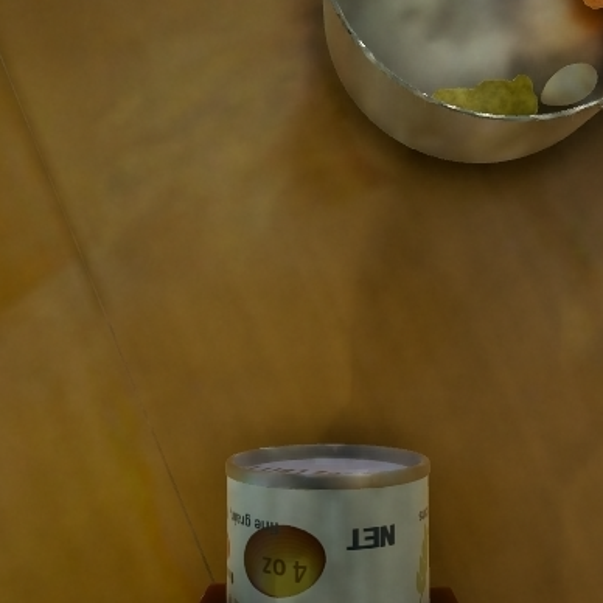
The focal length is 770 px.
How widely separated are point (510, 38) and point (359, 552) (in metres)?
0.139

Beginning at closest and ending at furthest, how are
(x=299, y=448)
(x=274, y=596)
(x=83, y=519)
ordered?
(x=274, y=596), (x=299, y=448), (x=83, y=519)

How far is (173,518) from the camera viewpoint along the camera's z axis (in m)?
0.197

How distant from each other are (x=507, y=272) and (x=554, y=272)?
1.2 centimetres

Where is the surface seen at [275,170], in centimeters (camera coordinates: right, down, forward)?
(-0.7, -3.5, 20.2)

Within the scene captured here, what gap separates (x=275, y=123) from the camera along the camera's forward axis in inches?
7.98

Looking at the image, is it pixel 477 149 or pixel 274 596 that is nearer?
pixel 274 596

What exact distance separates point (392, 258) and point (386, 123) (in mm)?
35

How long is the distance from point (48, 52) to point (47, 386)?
0.291 feet

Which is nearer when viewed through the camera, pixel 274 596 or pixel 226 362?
pixel 274 596

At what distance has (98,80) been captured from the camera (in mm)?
205

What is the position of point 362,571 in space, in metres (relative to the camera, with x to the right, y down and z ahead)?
(0.011, 0.048, 0.137)

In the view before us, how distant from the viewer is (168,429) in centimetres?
19.9

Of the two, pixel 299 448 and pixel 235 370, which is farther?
pixel 235 370

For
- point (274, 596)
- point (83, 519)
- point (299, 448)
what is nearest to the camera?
point (274, 596)

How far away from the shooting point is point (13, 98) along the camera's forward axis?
0.206 m

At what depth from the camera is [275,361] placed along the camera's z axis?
199mm

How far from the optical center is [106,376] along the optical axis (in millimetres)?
200

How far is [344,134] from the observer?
20.2 cm

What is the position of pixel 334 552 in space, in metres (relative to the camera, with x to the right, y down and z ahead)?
(0.006, 0.044, 0.137)

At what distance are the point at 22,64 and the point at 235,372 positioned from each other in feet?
0.328

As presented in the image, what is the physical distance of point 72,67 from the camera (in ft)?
0.675

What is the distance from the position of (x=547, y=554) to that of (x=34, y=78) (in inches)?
7.17
